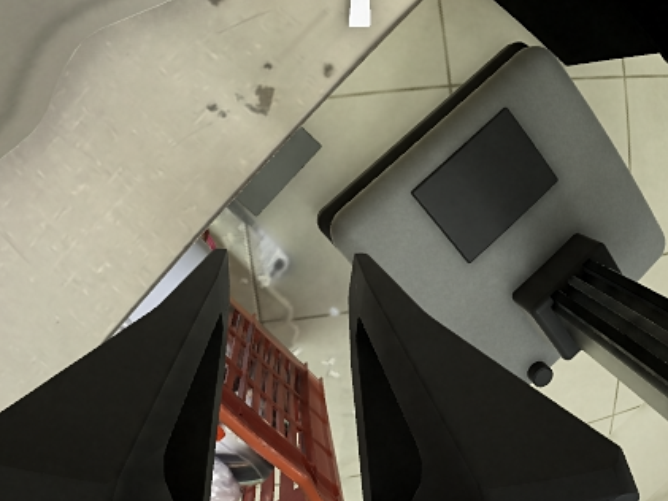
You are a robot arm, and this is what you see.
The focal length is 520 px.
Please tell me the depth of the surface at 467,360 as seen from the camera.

About 69 millimetres.

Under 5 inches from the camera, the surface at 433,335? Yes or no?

Yes.

